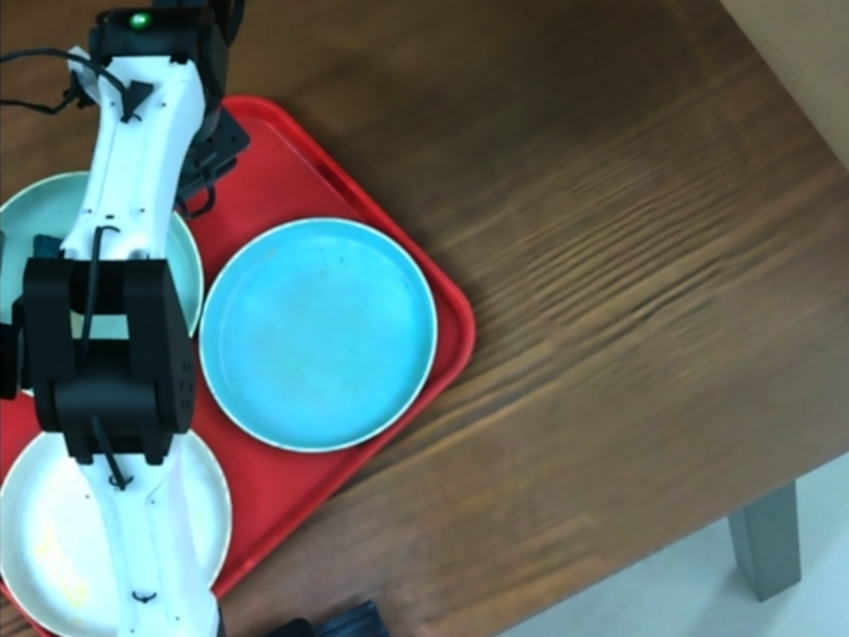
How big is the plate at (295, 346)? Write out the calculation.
Physical size ≈ 18.3 cm
Edges: (199, 335), (436, 335)
Apparent size = 436 - 199 = 237 px
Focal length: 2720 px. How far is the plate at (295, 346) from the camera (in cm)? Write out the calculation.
Depth = focal length · physical size / apparent size = 2720 · 18.3 / 237 = 210.0 cm
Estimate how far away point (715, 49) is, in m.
2.120
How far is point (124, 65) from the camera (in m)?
1.803
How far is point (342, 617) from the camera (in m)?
2.017
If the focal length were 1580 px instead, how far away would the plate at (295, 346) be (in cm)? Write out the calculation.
Depth = focal length · physical size / apparent size = 1580 · 18.3 / 237 = 122.0 cm
